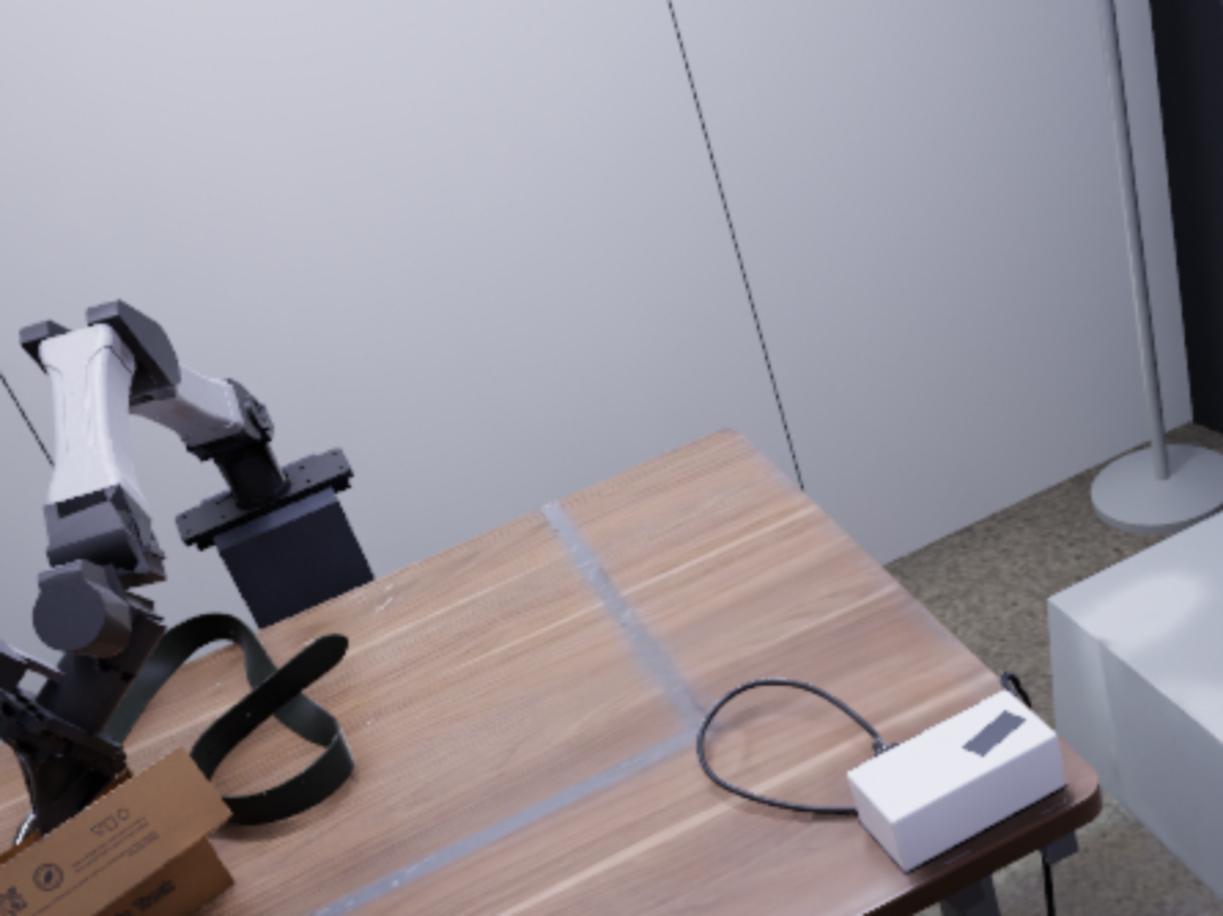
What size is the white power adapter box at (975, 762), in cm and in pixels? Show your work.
True size ≈ 15.4 cm
Edges: (861, 824), (1046, 724)
Size in the image = √((1046 − 861)² + (824 − 724)²) = 210 px
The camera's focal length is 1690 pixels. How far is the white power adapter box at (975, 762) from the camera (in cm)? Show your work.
Depth = focal length × true size / size in the image = 1690 × 15.4 / 210 = 123.9 cm
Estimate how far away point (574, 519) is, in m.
1.715
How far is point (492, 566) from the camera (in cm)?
168.0
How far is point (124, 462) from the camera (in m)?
1.433
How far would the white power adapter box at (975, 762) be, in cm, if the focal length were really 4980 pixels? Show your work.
Depth = focal length × true size / size in the image = 4980 × 15.4 / 210 = 365.2 cm
